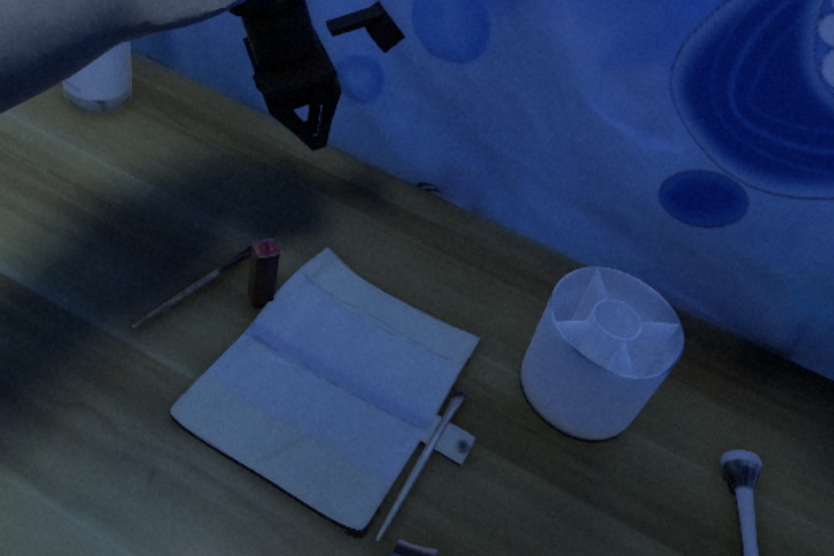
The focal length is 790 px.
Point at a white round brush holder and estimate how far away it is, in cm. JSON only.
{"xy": [585, 373], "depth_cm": 66.6}
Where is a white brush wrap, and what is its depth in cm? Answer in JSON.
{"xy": [326, 405], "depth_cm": 69.6}
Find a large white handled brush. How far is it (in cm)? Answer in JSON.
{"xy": [741, 471], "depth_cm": 70.3}
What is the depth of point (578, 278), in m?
0.741
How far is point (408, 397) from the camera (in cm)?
71.8
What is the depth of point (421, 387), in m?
0.728
